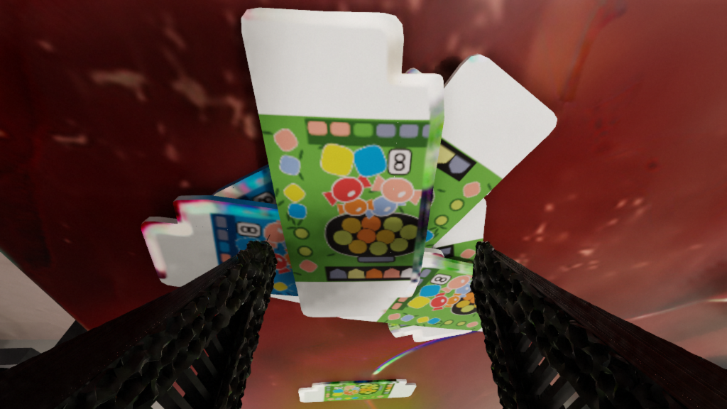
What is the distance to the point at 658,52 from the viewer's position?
3.54 inches

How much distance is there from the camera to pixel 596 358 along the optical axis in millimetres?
46

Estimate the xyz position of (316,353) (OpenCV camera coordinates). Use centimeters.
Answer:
(-4.1, 13.1, 23.0)

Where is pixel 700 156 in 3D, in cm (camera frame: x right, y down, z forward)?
(15.4, -2.2, 12.0)

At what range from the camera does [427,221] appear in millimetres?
108

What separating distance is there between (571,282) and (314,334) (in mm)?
191

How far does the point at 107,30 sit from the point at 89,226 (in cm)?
9.3

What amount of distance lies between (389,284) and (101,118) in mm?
131

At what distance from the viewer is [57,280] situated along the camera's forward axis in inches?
5.73

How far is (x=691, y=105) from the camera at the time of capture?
10.3 cm

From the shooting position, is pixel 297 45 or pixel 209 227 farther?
pixel 209 227

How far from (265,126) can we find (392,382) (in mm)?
302

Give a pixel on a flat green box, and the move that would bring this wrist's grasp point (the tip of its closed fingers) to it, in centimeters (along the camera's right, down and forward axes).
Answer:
(334, 87), offset (-1.2, -5.5, -1.9)

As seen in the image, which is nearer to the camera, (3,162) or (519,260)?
(3,162)

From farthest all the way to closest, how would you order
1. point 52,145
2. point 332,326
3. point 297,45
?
point 332,326 → point 52,145 → point 297,45

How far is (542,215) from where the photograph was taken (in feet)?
0.451

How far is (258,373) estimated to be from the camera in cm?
25.1

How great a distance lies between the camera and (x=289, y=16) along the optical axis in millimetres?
71
